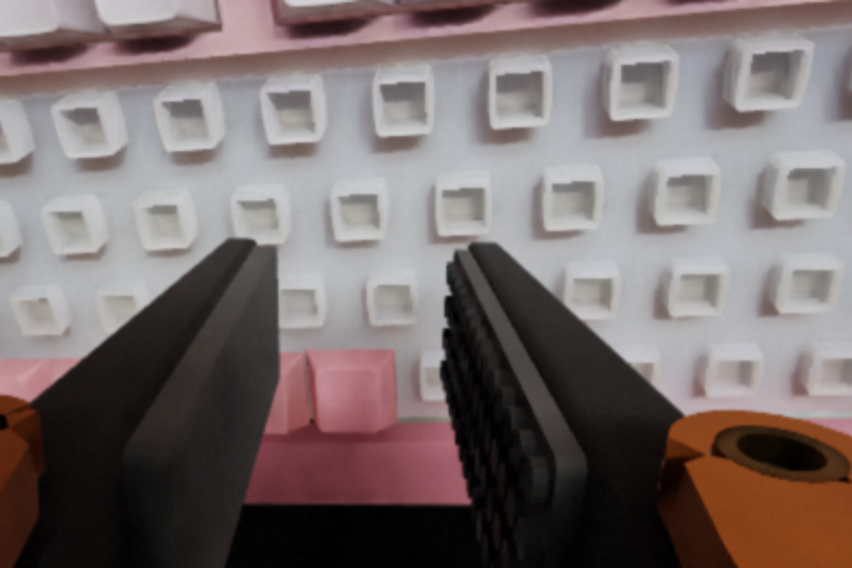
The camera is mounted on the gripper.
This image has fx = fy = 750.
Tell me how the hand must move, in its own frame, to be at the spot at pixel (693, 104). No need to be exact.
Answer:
right: 5 cm, up: 3 cm and forward: 3 cm
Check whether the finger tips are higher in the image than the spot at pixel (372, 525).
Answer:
yep
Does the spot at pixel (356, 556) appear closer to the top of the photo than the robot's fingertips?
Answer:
nope
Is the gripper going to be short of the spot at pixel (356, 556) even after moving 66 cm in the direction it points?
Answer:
nope
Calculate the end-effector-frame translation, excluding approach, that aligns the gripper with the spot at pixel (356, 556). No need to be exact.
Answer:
left: 0 cm and down: 24 cm
